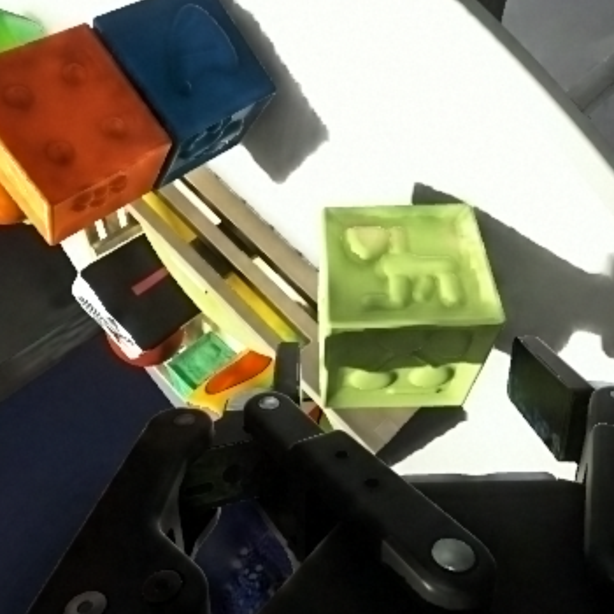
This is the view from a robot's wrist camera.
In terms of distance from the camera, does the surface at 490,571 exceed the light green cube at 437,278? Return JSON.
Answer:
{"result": false}
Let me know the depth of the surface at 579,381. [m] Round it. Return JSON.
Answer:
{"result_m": 0.13}
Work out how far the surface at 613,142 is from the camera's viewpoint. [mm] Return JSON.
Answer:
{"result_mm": 1155}
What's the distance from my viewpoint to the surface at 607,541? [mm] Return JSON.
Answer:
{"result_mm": 71}
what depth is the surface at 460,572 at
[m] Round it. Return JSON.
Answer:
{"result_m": 0.07}
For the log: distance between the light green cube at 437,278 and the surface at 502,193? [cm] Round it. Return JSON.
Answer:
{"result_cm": 4}
